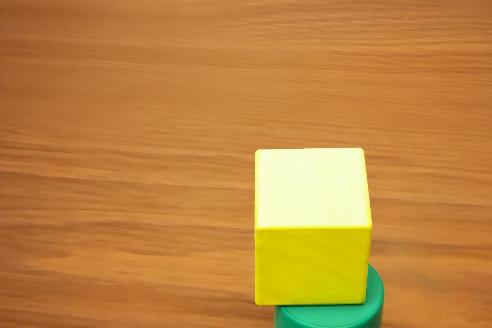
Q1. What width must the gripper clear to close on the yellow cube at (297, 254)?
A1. Close to 29 millimetres.

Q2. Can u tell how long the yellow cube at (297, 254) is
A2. 40 millimetres.

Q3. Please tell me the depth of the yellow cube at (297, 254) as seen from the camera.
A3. 303 millimetres, roughly.

